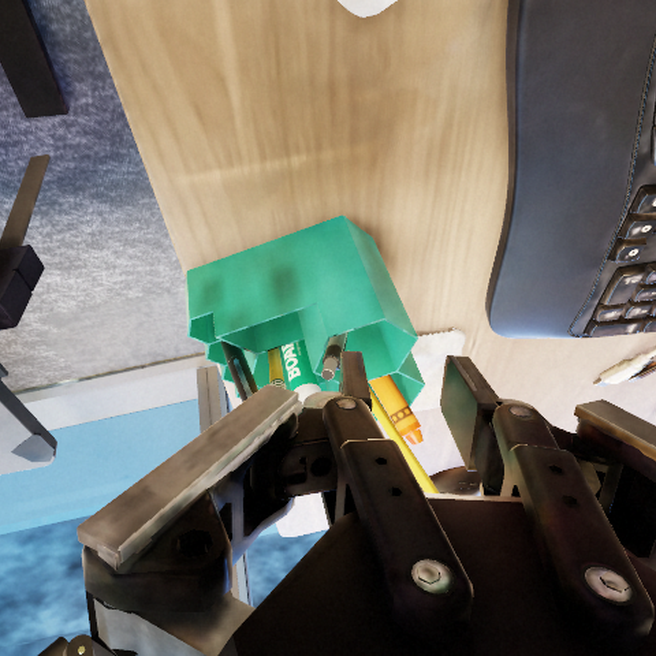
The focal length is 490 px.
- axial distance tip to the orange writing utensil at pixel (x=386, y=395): 125 mm.
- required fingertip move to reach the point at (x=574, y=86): Right by 94 mm, up by 104 mm and forward by 113 mm.
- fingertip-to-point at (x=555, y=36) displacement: Right by 75 mm, up by 123 mm and forward by 98 mm.
